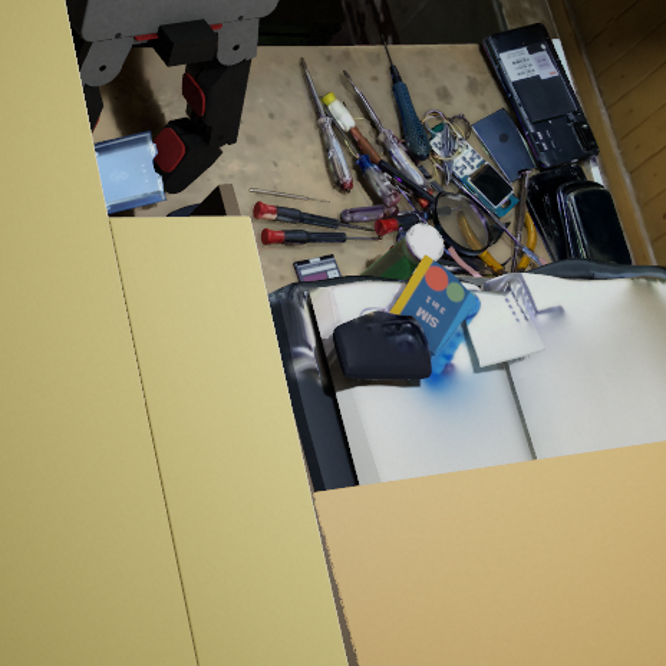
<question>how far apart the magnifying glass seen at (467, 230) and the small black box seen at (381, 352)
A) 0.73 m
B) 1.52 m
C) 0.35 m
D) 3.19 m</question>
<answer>C) 0.35 m</answer>
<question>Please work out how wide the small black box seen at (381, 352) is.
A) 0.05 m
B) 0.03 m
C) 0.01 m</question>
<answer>A) 0.05 m</answer>
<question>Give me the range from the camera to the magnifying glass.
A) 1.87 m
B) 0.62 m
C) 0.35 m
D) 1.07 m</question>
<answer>A) 1.87 m</answer>
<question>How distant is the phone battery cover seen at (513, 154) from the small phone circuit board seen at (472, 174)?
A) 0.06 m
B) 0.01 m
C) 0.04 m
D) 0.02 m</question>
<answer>A) 0.06 m</answer>
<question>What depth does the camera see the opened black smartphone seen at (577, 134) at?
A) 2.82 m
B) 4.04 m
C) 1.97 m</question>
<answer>C) 1.97 m</answer>
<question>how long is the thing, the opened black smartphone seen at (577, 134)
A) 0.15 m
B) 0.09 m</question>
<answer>A) 0.15 m</answer>
